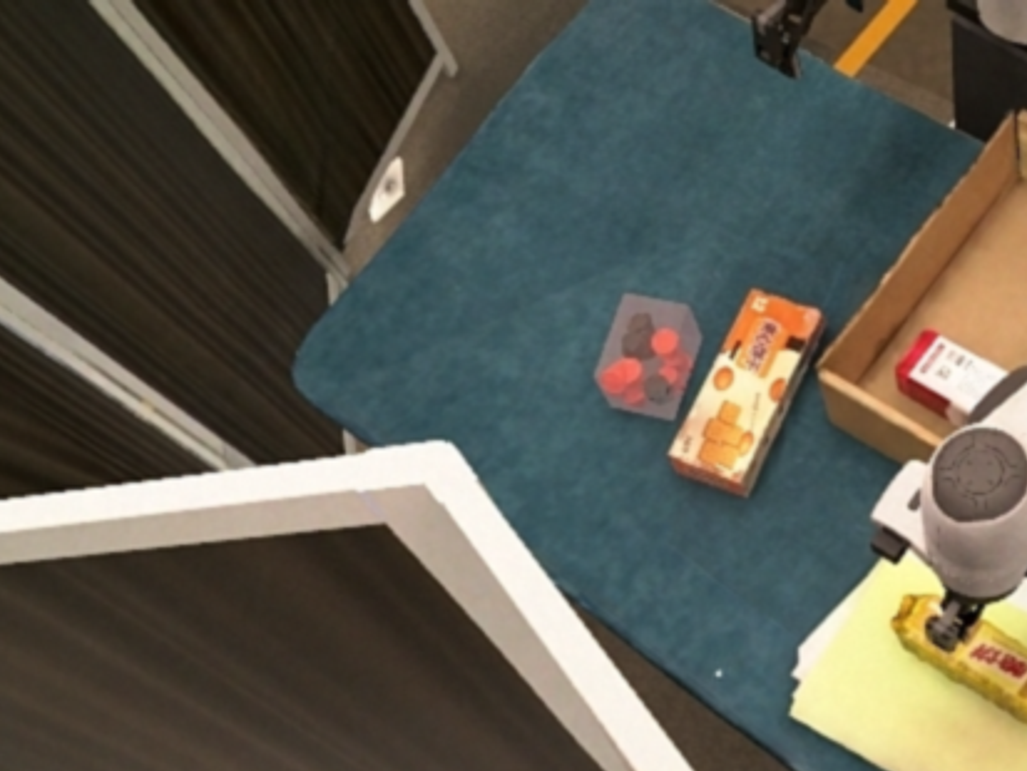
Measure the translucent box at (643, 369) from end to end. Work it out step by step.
Actual size: about 13.1 cm
Edge pixels: (629, 409), (668, 301)
Size in pixels = sqrt((668 - 629)^2 + (409 - 301)^2) = 115 px
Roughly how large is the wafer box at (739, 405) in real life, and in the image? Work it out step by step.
Actual size: about 22.3 cm
Edge pixels: (705, 482), (787, 301)
Size in pixels = sqrt((787 - 705)^2 + (482 - 301)^2) = 199 px
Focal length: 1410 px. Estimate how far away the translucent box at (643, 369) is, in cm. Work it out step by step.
Depth = focal length * actual size / size in pixels = 1410 * 13.1 / 115 = 160.6 cm
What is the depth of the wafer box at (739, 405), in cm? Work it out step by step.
Depth = focal length * actual size / size in pixels = 1410 * 22.3 / 199 = 158.0 cm
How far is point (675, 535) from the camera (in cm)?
157.1
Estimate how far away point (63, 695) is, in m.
0.808
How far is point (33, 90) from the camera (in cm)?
172.9
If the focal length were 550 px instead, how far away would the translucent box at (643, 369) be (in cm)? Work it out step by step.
Depth = focal length * actual size / size in pixels = 550 * 13.1 / 115 = 62.7 cm
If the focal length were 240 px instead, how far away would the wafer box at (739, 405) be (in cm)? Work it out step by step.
Depth = focal length * actual size / size in pixels = 240 * 22.3 / 199 = 26.9 cm
